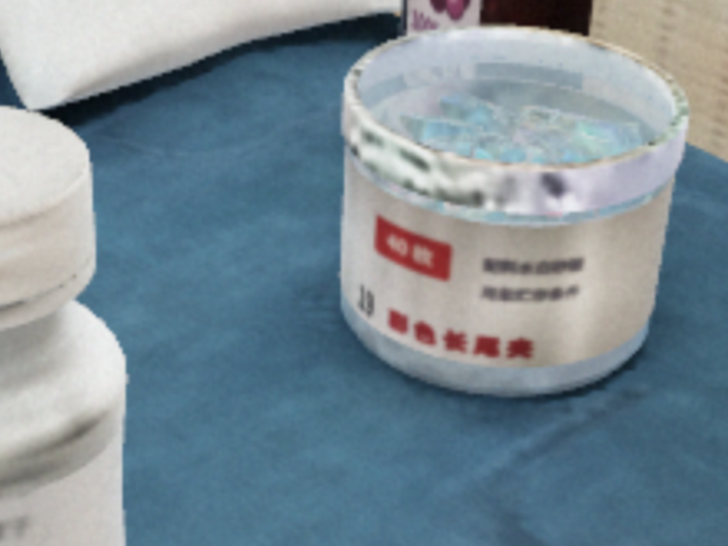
<question>Please report the distance between the lens and the point at 147,256. Tell me briefly.</question>
<answer>Its depth is about 56.1 cm.</answer>
<question>Please report the distance between the lens and the point at 110,210. Tell me briefly.</question>
<answer>Its depth is about 58.6 cm.</answer>
<question>Please report the distance between the lens and the point at 617,405. Tell me briefly.</question>
<answer>Its depth is about 50.1 cm.</answer>
<question>Please report the distance between the lens and the point at 210,359. Tell me briefly.</question>
<answer>Its depth is about 51.1 cm.</answer>
<question>Please report the distance between the lens and the point at 488,243. Tell me briefly.</question>
<answer>Its depth is about 47.2 cm.</answer>
<question>Please report the distance between the lens and the point at 18,47. Tell me briefly.</question>
<answer>Its depth is about 64.7 cm.</answer>
<question>Estimate how far from the lens the point at 507,349 is. Tell me briefly.</question>
<answer>48.8 cm, roughly.</answer>
